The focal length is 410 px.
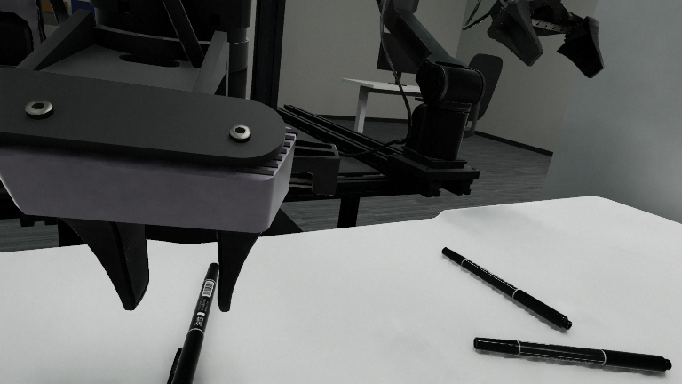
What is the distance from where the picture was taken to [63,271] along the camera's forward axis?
32.3 centimetres

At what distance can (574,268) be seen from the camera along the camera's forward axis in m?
0.453

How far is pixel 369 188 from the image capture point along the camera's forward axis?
74.5 cm

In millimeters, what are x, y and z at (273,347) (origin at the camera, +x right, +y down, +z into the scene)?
(-44, 103, 272)

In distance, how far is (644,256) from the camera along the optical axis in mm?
517

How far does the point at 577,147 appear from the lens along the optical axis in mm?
921

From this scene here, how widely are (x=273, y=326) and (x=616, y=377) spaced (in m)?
0.244

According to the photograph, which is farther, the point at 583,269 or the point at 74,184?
the point at 583,269

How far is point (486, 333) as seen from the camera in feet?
1.041

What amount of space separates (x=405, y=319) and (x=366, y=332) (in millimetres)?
39

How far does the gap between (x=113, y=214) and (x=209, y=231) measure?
0.847 metres

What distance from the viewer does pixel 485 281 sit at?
39.5 cm

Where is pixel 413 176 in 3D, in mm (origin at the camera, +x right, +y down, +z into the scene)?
(125, -27, 710)

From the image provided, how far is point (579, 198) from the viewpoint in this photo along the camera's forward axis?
752mm

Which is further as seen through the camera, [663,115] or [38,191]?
[663,115]

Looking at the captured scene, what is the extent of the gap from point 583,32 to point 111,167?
1.977ft

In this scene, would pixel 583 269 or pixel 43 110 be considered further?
pixel 583 269
